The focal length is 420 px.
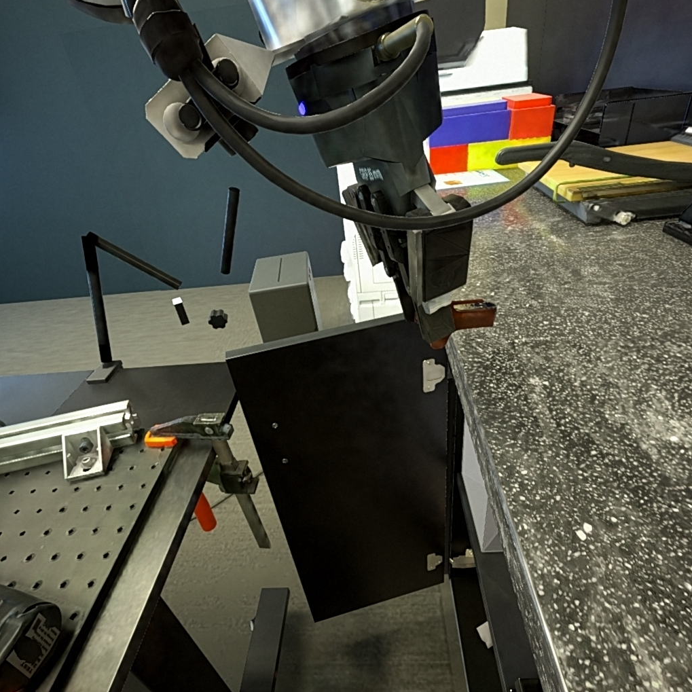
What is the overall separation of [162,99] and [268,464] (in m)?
0.578

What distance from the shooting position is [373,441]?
2.210 ft

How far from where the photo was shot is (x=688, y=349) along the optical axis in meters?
0.380

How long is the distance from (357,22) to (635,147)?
36.94 inches

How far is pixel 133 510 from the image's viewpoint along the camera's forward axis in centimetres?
41.7

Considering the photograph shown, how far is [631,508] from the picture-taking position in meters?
0.259

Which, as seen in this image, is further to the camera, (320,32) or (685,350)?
(685,350)

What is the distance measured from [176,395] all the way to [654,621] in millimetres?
554

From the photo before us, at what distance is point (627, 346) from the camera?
394mm

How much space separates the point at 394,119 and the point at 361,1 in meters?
0.046

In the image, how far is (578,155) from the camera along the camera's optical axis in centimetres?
60.9

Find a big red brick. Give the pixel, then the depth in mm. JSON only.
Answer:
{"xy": [538, 111], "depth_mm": 981}

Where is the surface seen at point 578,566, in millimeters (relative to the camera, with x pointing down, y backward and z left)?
(124, -234, -131)

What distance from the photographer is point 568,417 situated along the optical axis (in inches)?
12.91

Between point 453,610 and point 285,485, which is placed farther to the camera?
point 453,610

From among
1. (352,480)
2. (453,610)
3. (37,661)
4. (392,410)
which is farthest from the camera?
(453,610)

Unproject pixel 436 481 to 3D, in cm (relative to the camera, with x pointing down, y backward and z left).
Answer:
(25.0, -76.5, -16.8)

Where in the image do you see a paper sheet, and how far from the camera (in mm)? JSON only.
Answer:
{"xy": [494, 178], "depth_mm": 983}

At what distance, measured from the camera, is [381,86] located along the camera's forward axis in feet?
0.401

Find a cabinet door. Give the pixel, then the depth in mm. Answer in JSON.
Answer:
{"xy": [369, 481], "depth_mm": 721}

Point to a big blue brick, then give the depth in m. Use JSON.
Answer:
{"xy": [481, 115], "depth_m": 1.001}
